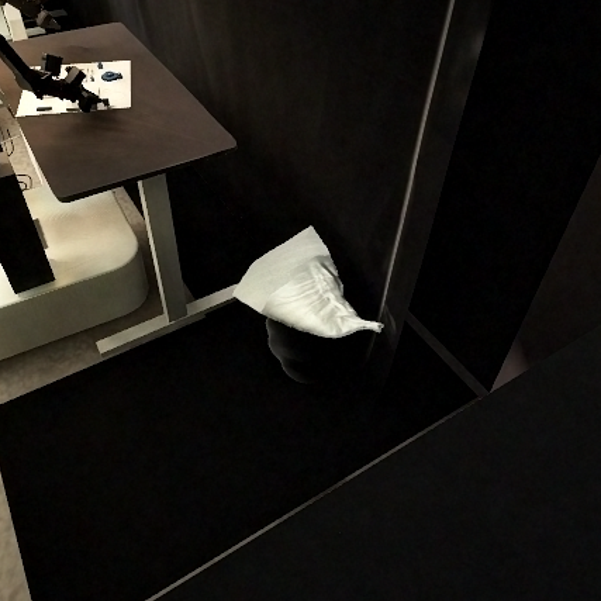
(1) quick q: the surface at (x=515, y=0) farther from cam than the white crumpled fabric seen at (x=314, y=292)?
Solution: no
(2) depth of the surface at (x=127, y=313)
[metres] Leave out the unit.
Solution: 2.26
(3) Estimate depth: the surface at (x=95, y=45). [metres] Leave out the unit.
Solution: 2.30
(4) What is the depth value of the surface at (x=462, y=165), in metres? Leave out the unit.
Solution: 1.78
(5) Straight-line distance, the white crumpled fabric seen at (x=314, y=292) to the surface at (x=95, y=45), in metres? Leave out the unit.
Solution: 1.47
(6) Estimate the distance from the camera to the surface at (x=118, y=140). [metres] Leave out the unit.
Solution: 1.82
(7) how far the surface at (x=118, y=140) from the surface at (x=127, y=313)
[metres] Leave out the unit.
Solution: 0.73
